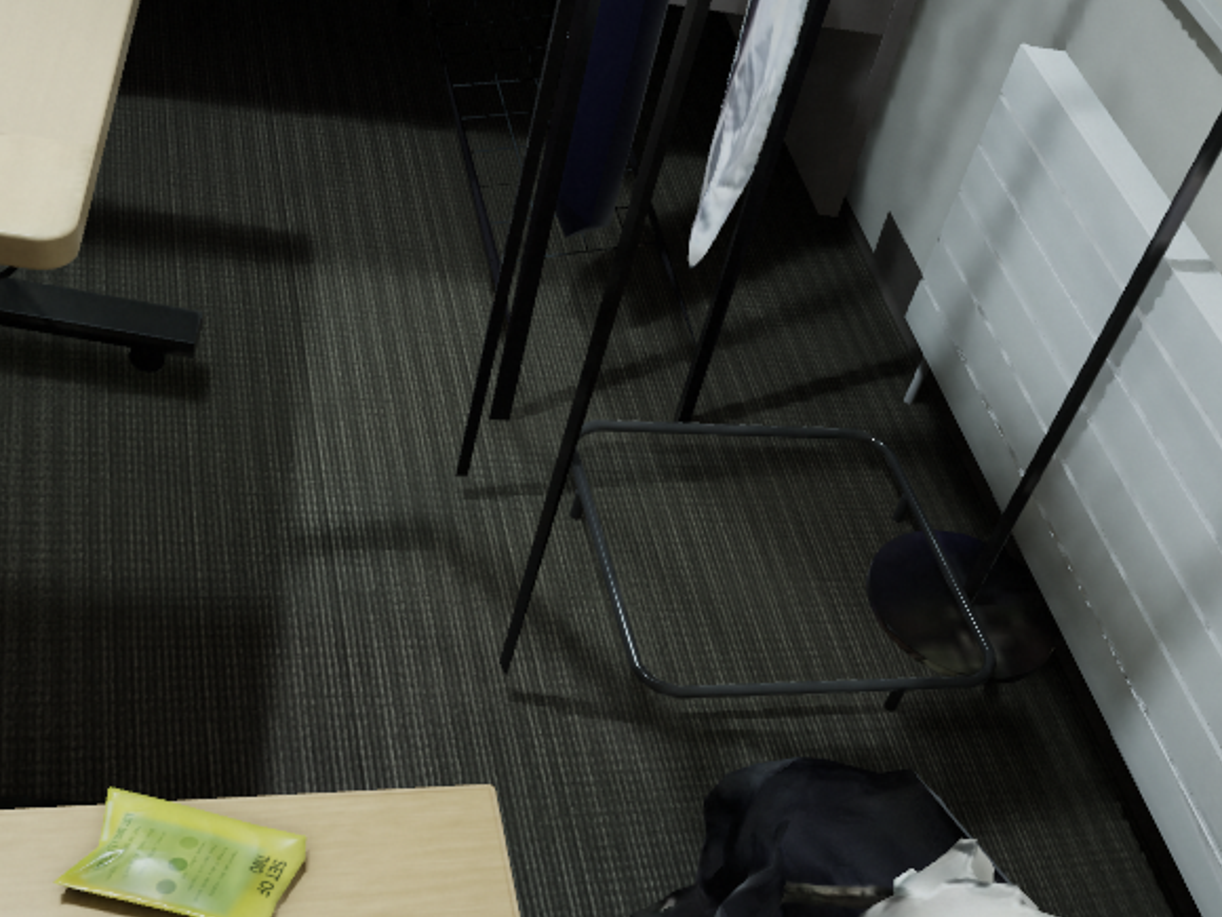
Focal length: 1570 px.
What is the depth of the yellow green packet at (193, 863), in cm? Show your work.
Real size ~ 8.9 cm
Opposite edges: (99, 839), (286, 887)
Apparent size = sqrt((286 - 99)**2 + (887 - 839)**2) = 193 px
Depth = focal length * real size / apparent size = 1570 * 8.9 / 193 = 72.4 cm
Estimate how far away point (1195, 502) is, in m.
1.760
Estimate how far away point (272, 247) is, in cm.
227.2
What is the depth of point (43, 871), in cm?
72.7
